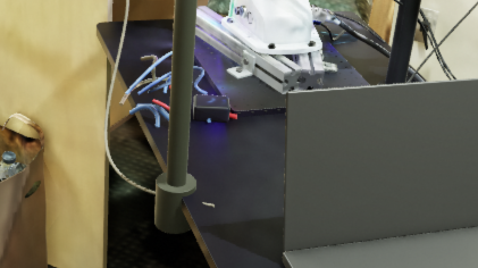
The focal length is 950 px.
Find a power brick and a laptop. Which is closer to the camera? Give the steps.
Power brick: at (218, 108), depth ≈ 164.9 cm
Laptop: at (341, 160), depth ≈ 131.2 cm
Depths: 131.2 < 164.9
Closer to the camera: laptop
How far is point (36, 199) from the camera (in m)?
2.269
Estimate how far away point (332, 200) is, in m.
1.327
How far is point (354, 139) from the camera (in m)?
1.309
